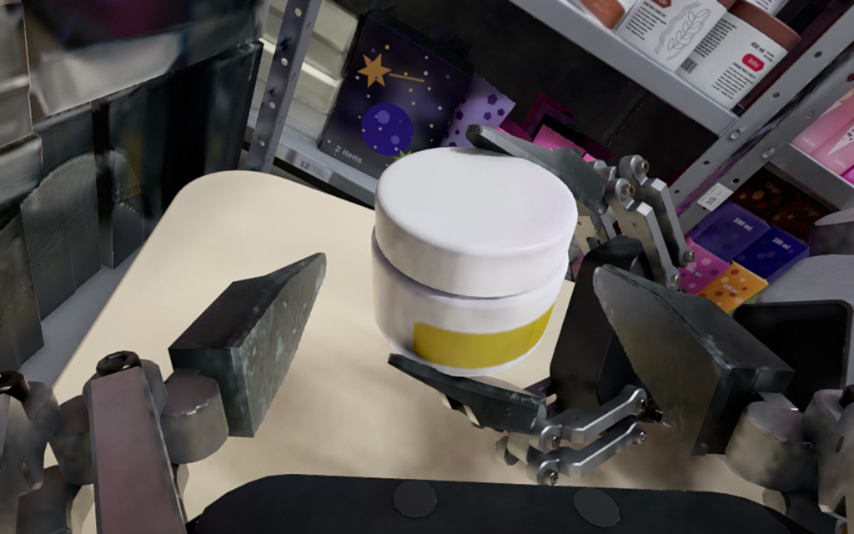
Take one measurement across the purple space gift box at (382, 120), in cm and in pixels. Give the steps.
True size ≈ 23.1 cm
Endpoints: (358, 170), (426, 35)
Size in pixels = √((426 − 358)² + (170 − 35)²) = 151 px
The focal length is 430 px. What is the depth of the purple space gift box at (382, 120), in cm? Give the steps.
Distance from the camera = focal length × true size ÷ size in pixels = 430 × 23.1 ÷ 151 = 65.8 cm
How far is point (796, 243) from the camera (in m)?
0.649
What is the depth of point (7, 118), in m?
0.193
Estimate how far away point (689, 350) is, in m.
0.083
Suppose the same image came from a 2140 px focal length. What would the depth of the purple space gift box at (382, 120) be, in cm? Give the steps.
Distance from the camera = focal length × true size ÷ size in pixels = 2140 × 23.1 ÷ 151 = 327.4 cm
